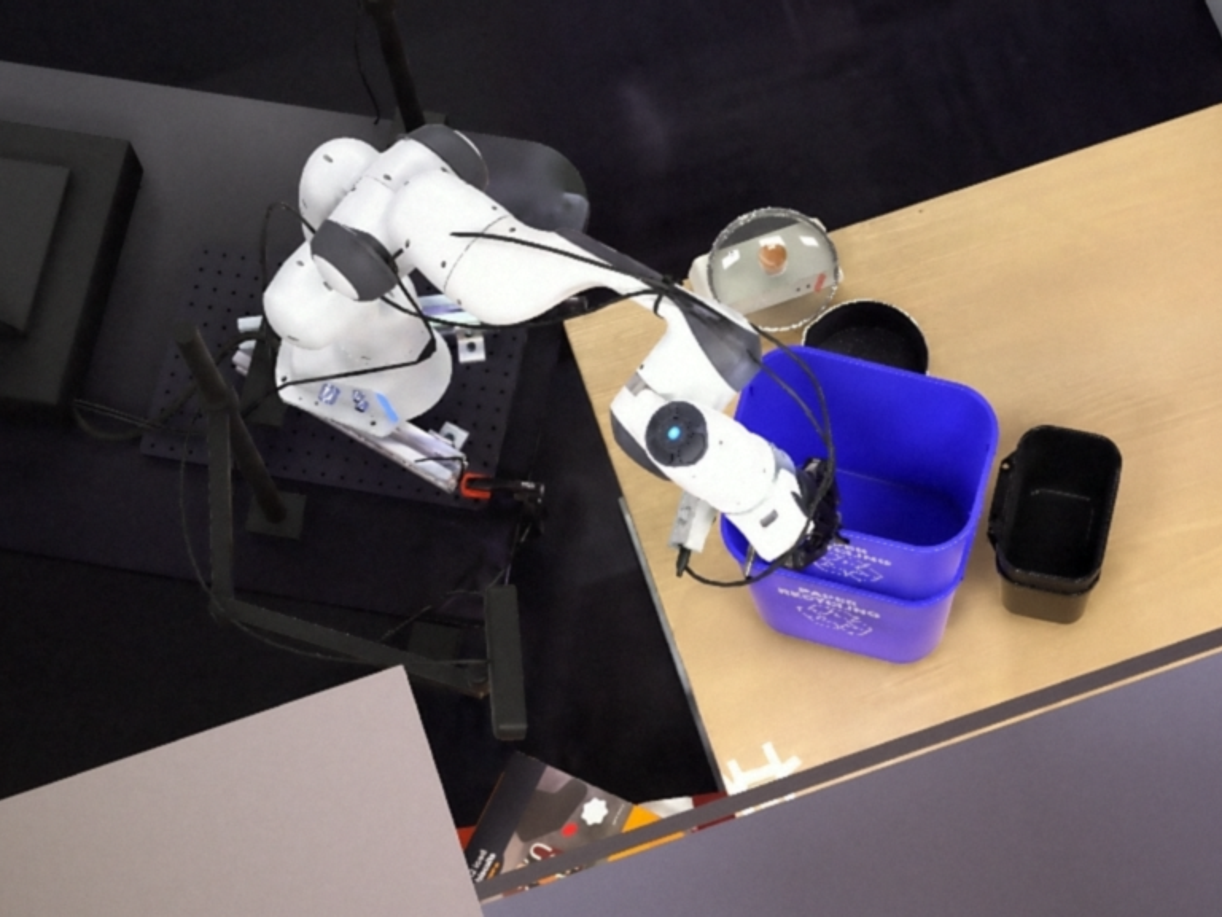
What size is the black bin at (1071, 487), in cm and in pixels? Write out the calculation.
Actual size ≈ 20.0 cm
Edges: (1036, 585), (1068, 428)
Size in the image = sqrt((1068 - 1036)^2 + (585 - 428)^2) = 160 px
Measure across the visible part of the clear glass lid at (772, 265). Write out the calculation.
Actual size ≈ 16.9 cm
Edges: (720, 233), (830, 301)
Size in the image = sqrt((830 - 720)^2 + (301 - 233)^2) = 129 px
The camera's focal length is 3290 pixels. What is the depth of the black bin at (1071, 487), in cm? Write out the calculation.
Depth = focal length * actual size / size in the image = 3290 * 20.0 / 160 = 411.2 cm
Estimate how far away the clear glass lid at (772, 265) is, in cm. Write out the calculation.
Depth = focal length * actual size / size in the image = 3290 * 16.9 / 129 = 431.0 cm
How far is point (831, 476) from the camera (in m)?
3.422
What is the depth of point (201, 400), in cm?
381.4
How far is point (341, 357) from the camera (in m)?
4.090
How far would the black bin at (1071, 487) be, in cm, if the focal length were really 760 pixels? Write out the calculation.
Depth = focal length * actual size / size in the image = 760 * 20.0 / 160 = 95.0 cm
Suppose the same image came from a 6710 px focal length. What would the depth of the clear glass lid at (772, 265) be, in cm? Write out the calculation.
Depth = focal length * actual size / size in the image = 6710 * 16.9 / 129 = 879.1 cm
